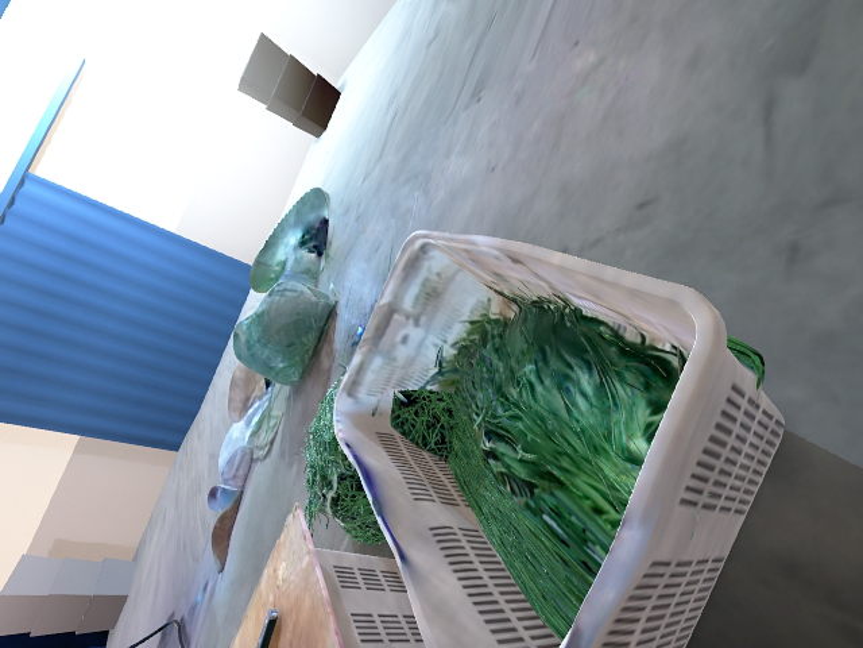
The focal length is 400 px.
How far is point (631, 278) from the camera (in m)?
0.402
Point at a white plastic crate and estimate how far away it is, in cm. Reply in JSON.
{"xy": [433, 560], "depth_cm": 58.1}
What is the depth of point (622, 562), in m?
0.319
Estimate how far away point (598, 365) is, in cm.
59.1
